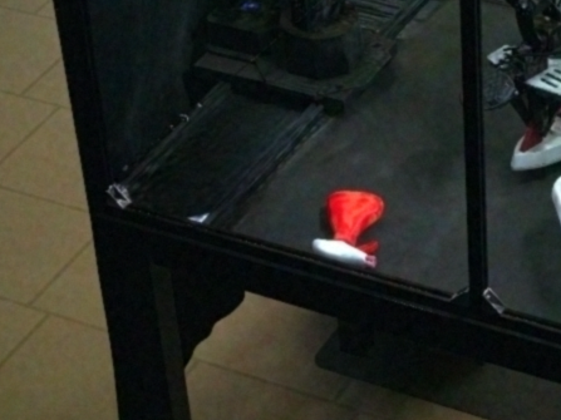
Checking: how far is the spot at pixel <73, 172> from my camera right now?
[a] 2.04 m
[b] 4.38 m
b
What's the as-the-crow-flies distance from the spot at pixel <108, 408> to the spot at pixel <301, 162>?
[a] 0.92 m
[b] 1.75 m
a
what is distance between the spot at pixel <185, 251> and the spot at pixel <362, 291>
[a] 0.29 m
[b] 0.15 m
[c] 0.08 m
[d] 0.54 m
a
